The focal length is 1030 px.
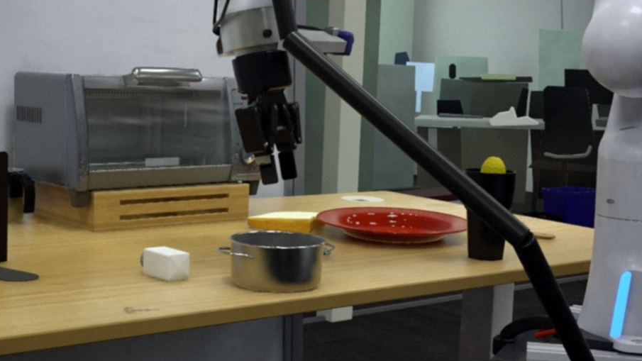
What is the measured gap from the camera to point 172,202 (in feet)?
5.54

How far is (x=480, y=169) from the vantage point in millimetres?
1540

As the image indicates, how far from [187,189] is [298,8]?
0.63m

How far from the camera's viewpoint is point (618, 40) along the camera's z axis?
1084 millimetres

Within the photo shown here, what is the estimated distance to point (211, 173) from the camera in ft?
5.71

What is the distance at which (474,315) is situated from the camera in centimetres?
199.4

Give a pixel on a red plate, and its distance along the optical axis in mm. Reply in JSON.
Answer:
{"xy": [411, 223], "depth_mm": 1769}

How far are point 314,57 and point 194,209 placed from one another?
0.94 m

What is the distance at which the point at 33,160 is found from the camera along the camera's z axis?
5.490 ft

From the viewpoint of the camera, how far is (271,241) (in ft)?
4.36

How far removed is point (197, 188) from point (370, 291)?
53.0 centimetres

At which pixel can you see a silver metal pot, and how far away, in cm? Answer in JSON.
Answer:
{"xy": [272, 263], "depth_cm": 121.8}

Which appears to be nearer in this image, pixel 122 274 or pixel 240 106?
pixel 122 274

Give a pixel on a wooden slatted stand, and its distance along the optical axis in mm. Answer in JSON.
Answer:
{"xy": [162, 203], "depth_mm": 1675}

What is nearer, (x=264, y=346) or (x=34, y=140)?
(x=34, y=140)

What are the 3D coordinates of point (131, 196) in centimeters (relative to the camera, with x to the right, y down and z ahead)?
(-30.4, 2.5, 163.5)

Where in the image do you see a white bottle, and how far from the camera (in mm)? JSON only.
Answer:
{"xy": [153, 264], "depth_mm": 1277}

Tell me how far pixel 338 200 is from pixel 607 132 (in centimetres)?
94.4

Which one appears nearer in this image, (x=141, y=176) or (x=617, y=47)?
(x=617, y=47)

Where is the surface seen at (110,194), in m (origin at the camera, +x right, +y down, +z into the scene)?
(-0.333, 0.022, 1.609)

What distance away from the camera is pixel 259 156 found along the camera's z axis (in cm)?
131.7
